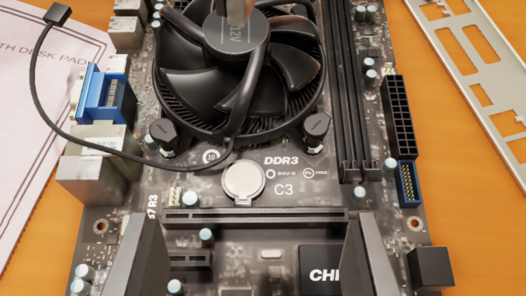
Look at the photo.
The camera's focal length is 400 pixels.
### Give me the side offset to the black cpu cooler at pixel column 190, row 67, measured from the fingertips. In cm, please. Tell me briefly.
3.3 cm to the left or so.

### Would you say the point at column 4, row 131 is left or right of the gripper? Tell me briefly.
Hmm, left.

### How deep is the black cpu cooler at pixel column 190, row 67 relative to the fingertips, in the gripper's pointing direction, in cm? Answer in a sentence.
That'd be 10.7 cm.

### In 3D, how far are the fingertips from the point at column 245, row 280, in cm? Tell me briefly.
Looks like 8.1 cm.

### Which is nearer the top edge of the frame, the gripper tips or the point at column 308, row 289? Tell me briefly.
The gripper tips are closer to the top edge than the point at column 308, row 289.

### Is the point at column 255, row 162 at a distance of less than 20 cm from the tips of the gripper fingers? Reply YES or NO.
YES

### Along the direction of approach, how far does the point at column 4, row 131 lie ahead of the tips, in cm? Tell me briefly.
The point at column 4, row 131: 10.9 cm.

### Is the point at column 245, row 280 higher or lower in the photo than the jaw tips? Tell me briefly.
In the photo, the point at column 245, row 280 appears lower than the jaw tips.

